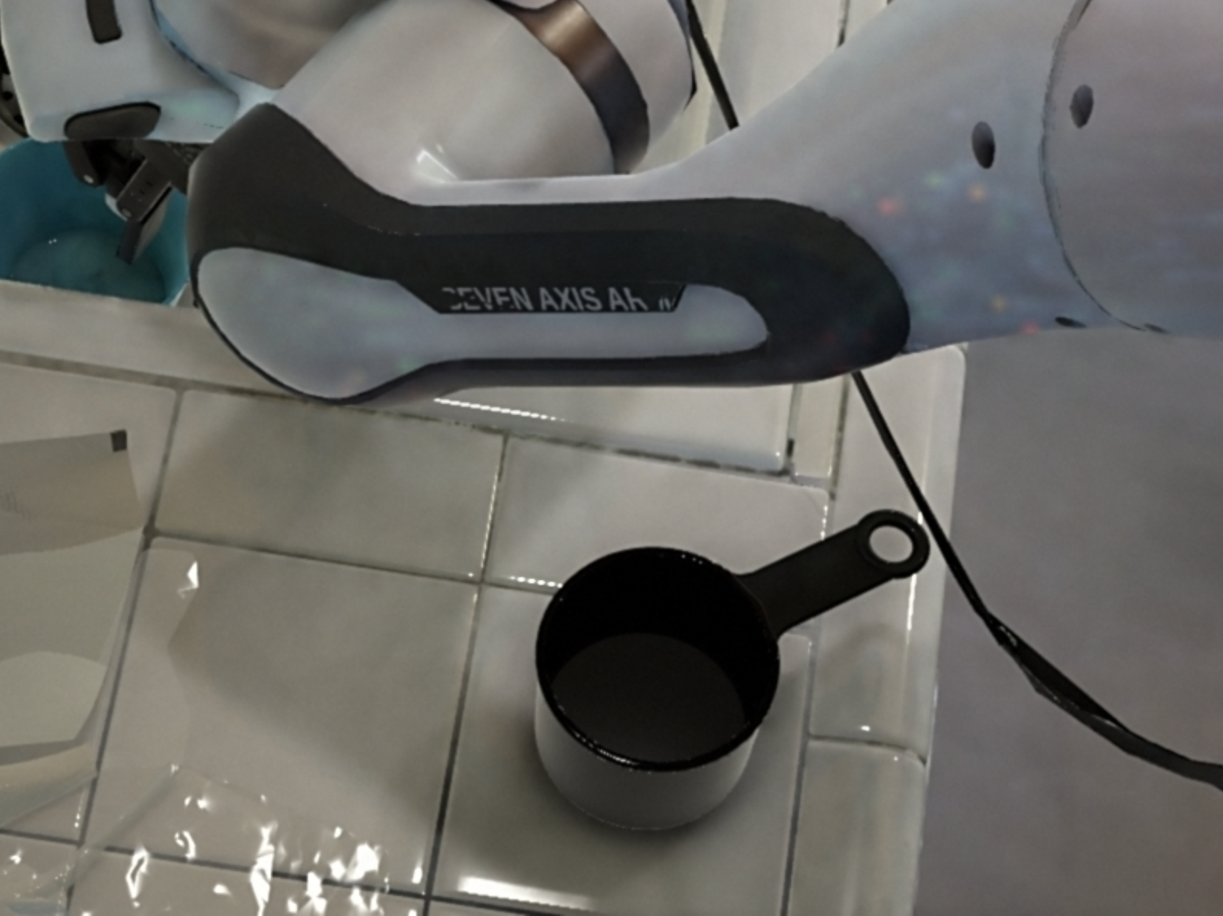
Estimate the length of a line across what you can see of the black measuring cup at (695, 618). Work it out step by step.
True size: about 6.8 cm
Opposite edges: (616, 550), (777, 689)
Size in the image = sqrt((777 - 616)^2 + (689 - 550)^2) = 213 px
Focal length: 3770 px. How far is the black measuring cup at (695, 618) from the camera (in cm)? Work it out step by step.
Depth = focal length * true size / size in the image = 3770 * 6.8 / 213 = 120.4 cm
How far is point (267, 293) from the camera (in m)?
1.11
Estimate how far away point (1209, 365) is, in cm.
237.3
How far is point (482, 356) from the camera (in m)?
1.09
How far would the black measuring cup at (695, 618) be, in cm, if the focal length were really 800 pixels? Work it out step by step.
Depth = focal length * true size / size in the image = 800 * 6.8 / 213 = 25.5 cm
